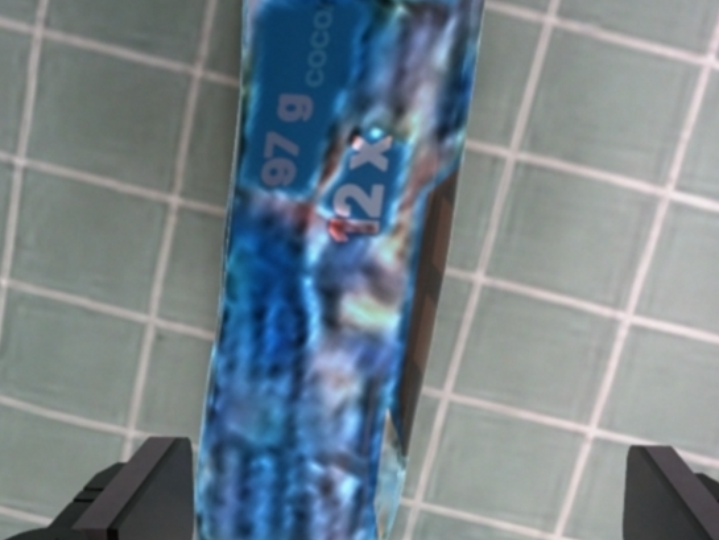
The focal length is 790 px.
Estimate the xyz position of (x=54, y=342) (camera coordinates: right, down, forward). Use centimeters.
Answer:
(-9.6, 2.3, 25.5)

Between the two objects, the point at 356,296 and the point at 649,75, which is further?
the point at 649,75

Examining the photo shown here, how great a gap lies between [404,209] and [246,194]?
0.130ft

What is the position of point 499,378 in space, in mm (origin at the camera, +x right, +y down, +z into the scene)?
(44, 34, 246)

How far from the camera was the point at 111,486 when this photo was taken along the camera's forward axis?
4.95 inches

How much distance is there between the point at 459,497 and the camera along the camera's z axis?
25.5 cm

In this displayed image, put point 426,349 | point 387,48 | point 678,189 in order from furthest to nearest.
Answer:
point 678,189 > point 426,349 > point 387,48

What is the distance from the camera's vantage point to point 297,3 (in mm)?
186

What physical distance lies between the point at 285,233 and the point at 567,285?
0.303ft

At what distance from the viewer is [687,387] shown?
0.796ft

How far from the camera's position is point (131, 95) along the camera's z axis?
0.779ft

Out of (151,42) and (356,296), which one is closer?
(356,296)

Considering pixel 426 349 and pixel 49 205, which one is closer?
pixel 426 349

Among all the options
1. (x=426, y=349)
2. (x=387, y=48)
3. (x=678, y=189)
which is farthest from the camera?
(x=678, y=189)

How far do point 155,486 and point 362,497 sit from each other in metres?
0.092

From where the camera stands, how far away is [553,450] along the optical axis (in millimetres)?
250

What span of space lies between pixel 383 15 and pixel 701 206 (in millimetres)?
114

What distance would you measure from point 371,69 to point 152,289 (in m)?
0.105

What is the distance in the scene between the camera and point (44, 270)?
0.250 metres

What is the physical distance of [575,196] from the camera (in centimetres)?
23.3

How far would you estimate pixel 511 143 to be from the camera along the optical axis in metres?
0.232

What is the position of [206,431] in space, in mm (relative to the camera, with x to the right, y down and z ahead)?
(-41, 43, 214)

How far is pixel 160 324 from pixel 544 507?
0.445 feet
